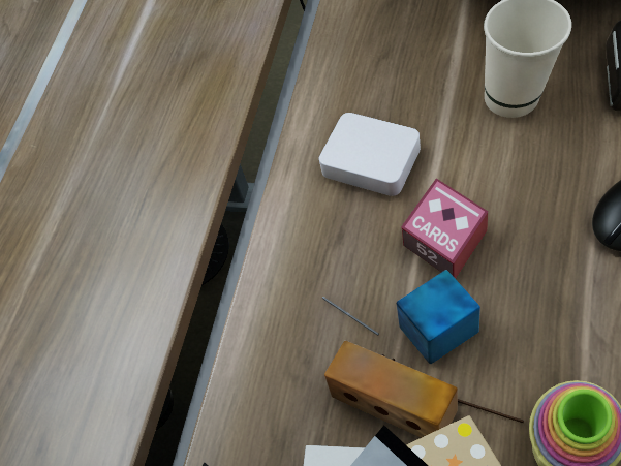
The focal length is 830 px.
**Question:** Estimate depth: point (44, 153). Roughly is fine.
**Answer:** It's roughly 37 inches from the lens.

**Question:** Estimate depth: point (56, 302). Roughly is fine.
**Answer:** It's roughly 32 inches from the lens.

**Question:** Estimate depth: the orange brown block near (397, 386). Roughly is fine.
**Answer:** It's roughly 28 inches from the lens.

